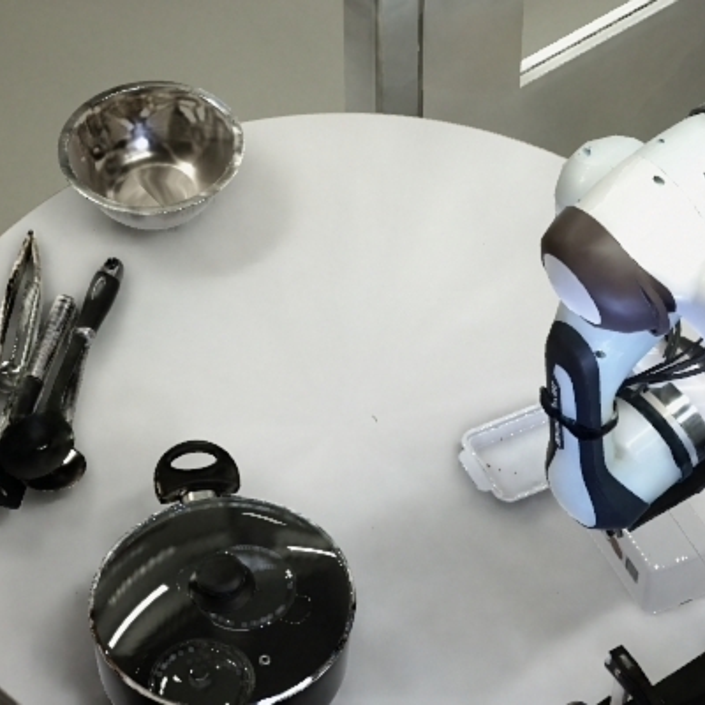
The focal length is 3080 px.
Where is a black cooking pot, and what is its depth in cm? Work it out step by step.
Location: (164, 480)
Edges: (153, 476), (236, 463)
Size in the image = √((236 - 153)² + (476 - 463)²) = 84 px
Actual size ≈ 8.0 cm
Distance = focal length × actual size / size in the image = 3080 × 8.0 / 84 = 293.3 cm
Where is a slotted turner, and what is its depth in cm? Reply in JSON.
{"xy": [30, 397], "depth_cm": 314.2}
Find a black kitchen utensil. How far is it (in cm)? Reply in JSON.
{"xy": [37, 432], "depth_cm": 313.0}
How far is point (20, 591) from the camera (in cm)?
301.0
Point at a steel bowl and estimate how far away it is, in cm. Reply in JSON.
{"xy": [145, 126], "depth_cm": 338.5}
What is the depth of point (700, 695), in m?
2.819
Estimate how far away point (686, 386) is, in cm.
269.3
